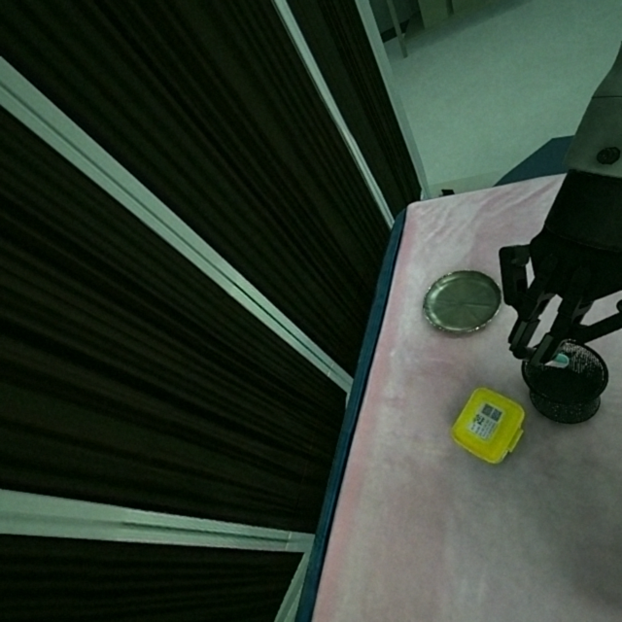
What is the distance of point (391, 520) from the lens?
531 mm

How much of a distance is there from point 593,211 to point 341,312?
2.906 feet

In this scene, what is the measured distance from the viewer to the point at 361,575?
1.679 feet

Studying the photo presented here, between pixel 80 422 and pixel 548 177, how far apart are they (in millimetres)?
974

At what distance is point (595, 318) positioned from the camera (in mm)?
534

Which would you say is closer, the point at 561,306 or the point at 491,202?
the point at 561,306

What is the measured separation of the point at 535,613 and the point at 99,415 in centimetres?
65.7

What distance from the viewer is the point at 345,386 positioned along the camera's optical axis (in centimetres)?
134.9

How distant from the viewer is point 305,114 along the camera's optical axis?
794 mm

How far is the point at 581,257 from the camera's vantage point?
0.28 meters

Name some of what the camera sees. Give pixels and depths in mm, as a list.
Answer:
- silver metal plate (469,289): 665 mm
- black pen holder (575,395): 493 mm

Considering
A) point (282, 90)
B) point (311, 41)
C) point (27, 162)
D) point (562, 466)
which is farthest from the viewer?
point (311, 41)

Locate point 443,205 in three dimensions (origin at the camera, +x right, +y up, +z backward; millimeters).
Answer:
(313, 249, -810)

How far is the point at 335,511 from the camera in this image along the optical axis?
572mm

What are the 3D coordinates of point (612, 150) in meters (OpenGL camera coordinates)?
(0.199, 0.106, -0.226)

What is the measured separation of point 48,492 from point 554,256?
67.9cm

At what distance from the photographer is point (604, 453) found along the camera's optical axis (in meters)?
0.45

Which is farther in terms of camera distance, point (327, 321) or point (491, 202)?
point (327, 321)
